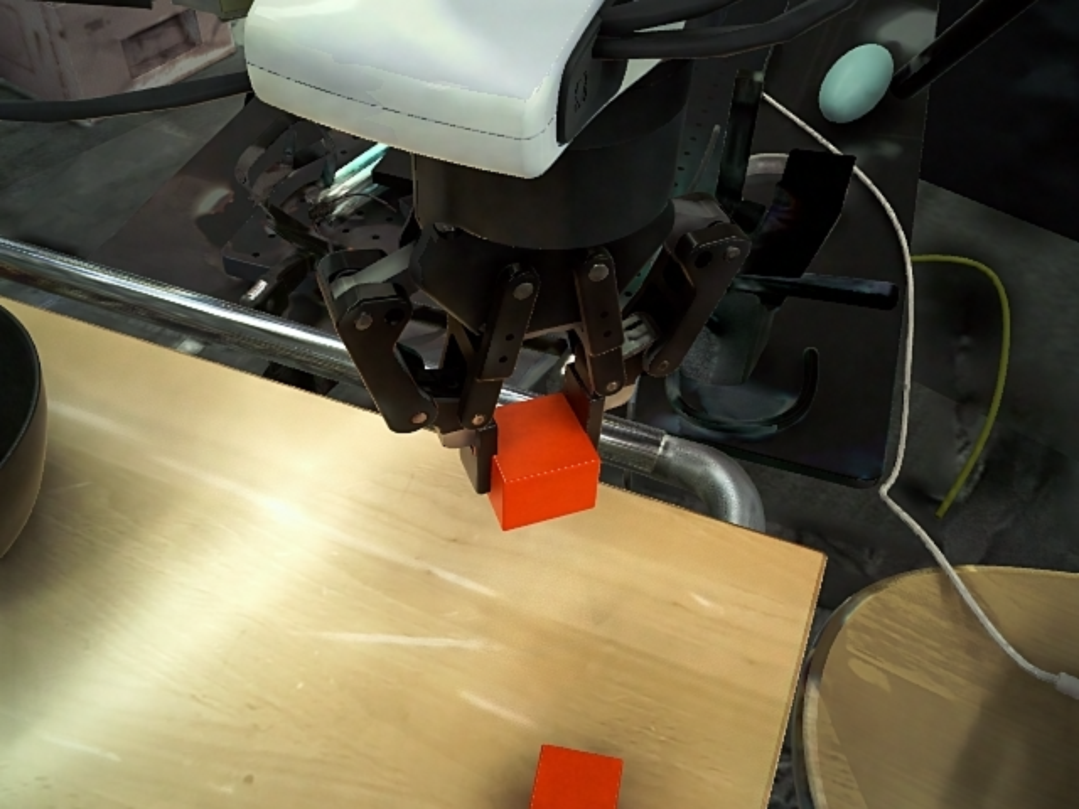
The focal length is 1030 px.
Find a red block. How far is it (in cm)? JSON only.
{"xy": [540, 462], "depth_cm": 35.9}
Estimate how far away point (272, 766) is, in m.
0.370
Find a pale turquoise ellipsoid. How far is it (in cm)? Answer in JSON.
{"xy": [869, 63], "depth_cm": 93.9}
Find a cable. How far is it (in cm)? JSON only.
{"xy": [1073, 686], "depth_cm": 48.7}
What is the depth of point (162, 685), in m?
0.390
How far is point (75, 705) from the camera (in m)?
0.384
